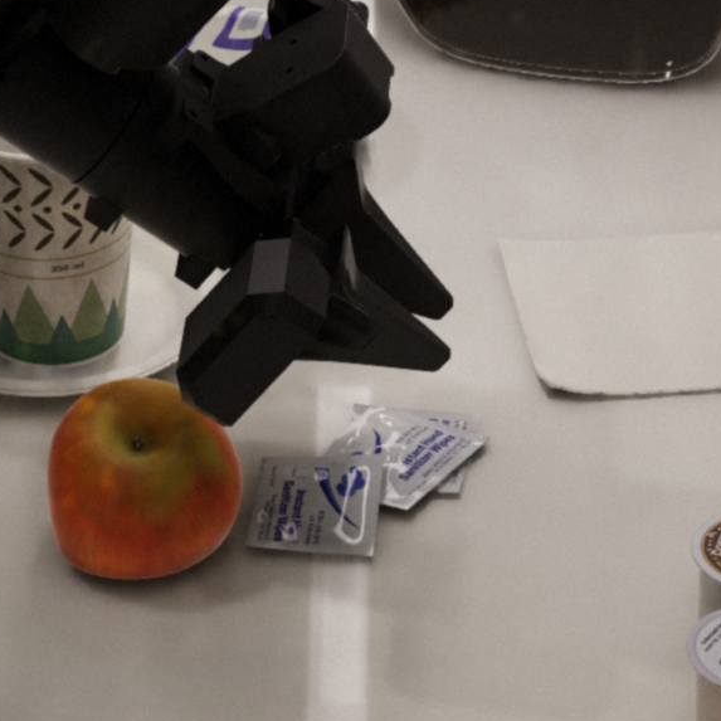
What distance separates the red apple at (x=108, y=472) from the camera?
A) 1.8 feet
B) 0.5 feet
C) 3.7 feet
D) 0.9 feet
C
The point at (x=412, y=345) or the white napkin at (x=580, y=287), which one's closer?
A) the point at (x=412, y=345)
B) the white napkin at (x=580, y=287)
A
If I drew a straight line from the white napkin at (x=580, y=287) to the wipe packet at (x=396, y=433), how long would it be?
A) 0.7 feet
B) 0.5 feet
B
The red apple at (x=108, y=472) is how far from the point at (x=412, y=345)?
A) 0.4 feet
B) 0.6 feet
A
